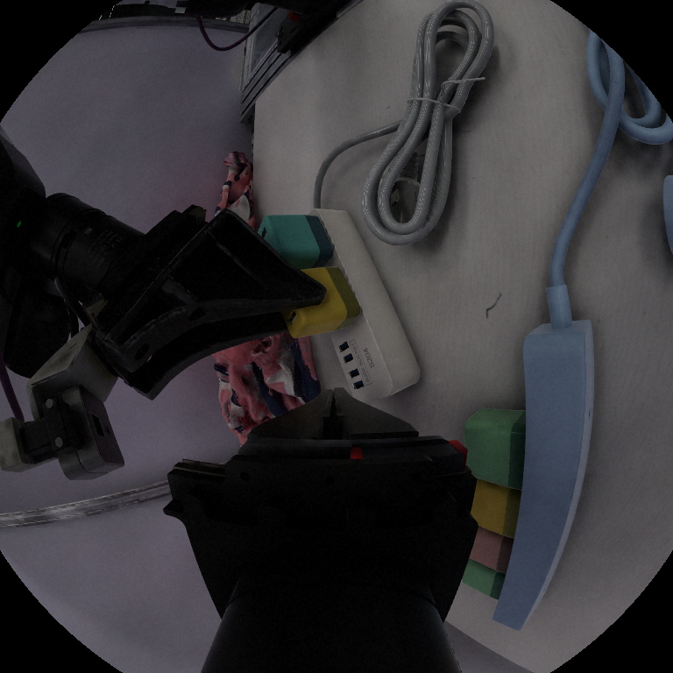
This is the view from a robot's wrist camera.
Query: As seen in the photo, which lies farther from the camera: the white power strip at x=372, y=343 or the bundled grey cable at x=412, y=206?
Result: the white power strip
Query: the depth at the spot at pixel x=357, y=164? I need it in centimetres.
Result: approx. 20.0cm
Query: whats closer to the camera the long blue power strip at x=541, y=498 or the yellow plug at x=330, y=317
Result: the long blue power strip
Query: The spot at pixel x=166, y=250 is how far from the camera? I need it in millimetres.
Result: approx. 136mm
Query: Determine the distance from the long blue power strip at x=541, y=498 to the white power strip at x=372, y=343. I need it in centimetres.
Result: approx. 13.9cm
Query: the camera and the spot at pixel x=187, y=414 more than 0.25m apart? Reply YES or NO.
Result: YES
